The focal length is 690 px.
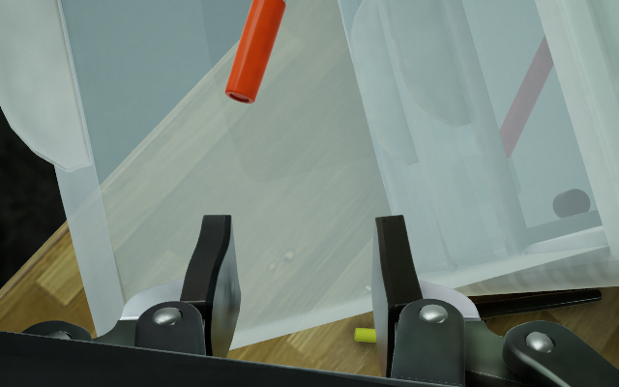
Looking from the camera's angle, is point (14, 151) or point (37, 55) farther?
point (14, 151)

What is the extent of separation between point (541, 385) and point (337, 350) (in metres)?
0.40

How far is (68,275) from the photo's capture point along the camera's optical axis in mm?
492

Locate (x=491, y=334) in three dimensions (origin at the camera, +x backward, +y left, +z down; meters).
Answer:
(-0.131, -0.034, 0.026)

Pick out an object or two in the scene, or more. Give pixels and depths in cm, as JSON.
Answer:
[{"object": "black marker", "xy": [576, 299], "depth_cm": 52.3}]

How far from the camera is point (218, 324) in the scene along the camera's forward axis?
0.14 meters

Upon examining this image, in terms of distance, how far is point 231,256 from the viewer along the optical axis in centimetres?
15.6

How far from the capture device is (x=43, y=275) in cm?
49.0

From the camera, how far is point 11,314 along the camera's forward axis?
19.02 inches

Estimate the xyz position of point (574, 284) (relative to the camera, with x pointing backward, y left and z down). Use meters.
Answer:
(-0.266, -0.102, 0.035)

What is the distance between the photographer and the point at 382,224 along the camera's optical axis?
16.1 centimetres

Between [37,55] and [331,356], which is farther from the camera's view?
[331,356]

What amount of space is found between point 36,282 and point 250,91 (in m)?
0.28

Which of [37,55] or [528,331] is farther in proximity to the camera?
[37,55]

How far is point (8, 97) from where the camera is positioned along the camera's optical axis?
0.22 m

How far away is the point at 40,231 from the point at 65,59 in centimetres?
109.0

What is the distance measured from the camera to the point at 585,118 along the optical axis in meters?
0.23

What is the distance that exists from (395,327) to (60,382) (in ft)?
0.38
